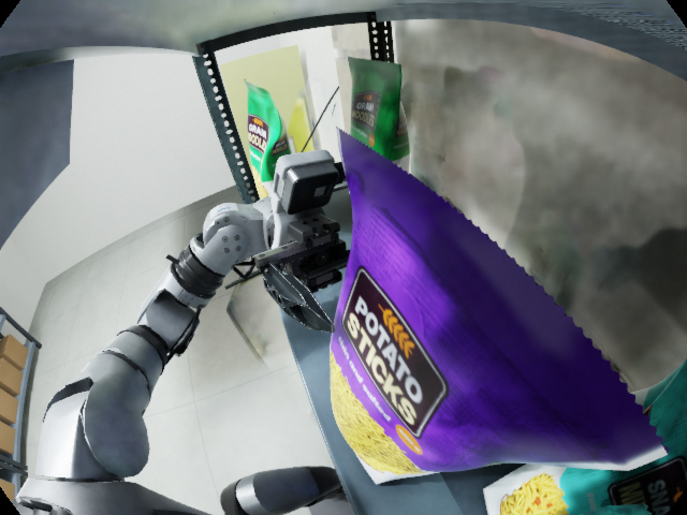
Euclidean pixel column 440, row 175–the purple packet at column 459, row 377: 566 mm.
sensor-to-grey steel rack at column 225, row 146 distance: 521 mm.
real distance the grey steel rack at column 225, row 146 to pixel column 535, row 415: 613 mm.
